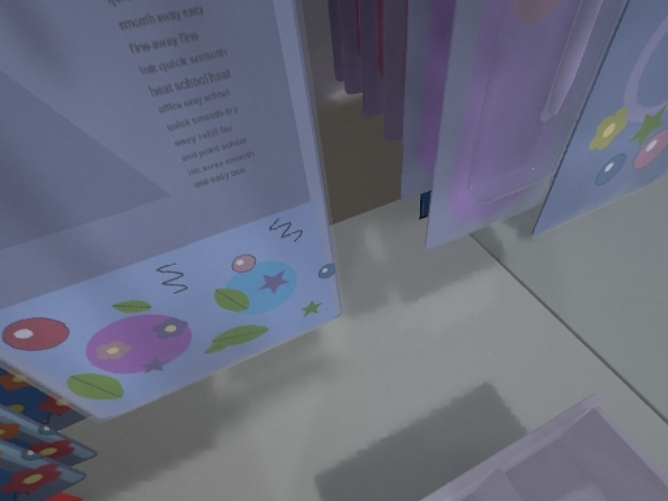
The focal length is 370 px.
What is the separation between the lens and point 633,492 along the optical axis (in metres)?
0.181

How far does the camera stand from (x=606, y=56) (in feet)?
0.308

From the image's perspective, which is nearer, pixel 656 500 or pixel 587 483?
pixel 656 500

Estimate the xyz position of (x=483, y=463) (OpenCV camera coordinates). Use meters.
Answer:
(0.074, 0.102, 0.171)

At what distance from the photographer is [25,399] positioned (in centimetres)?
13.0

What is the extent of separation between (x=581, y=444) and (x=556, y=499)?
3.5cm

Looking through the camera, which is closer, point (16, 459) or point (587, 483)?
point (16, 459)

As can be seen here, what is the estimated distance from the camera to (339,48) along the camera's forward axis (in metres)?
0.169

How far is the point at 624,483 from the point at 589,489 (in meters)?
0.028

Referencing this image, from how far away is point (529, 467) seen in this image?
8.57 inches

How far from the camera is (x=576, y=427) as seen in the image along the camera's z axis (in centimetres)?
20.5

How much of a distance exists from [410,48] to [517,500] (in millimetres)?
193

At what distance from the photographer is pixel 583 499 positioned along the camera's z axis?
20.4 cm

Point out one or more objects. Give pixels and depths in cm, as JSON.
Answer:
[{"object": "translucent hanging packet", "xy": [514, 102], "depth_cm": 7.6}]

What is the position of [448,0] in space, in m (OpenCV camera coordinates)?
(0.030, -0.064, 0.092)

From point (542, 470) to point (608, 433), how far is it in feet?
0.175

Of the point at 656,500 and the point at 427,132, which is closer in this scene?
the point at 427,132

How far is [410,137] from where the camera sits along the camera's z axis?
116 mm
